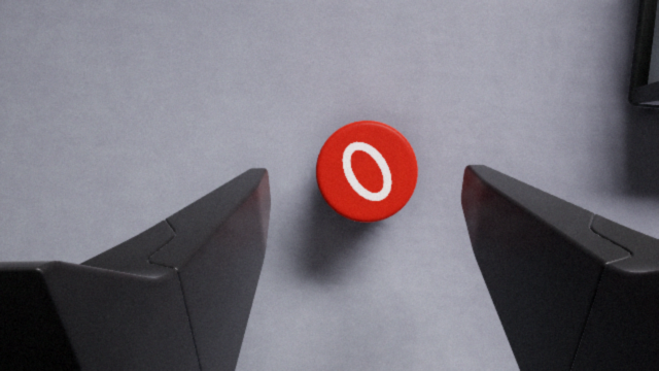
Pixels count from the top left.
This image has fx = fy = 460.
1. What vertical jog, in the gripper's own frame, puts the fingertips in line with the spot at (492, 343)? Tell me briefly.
Estimate: 66 mm down.
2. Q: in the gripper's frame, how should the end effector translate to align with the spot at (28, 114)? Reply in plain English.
Needs 112 mm left and 1 mm up to point at the spot at (28, 114).
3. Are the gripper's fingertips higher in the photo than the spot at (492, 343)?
Yes.
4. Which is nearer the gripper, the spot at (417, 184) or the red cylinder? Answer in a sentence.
My pick is the red cylinder.
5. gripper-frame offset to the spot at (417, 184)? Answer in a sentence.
The hand-frame displacement from the fingertips to the spot at (417, 184) is 20 mm right, 19 mm down and 37 mm forward.
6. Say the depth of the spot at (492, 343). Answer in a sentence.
The depth is 154 mm.
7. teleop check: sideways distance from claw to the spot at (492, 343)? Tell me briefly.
About 46 mm right.
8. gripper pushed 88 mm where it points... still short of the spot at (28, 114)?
No.
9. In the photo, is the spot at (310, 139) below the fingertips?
No.
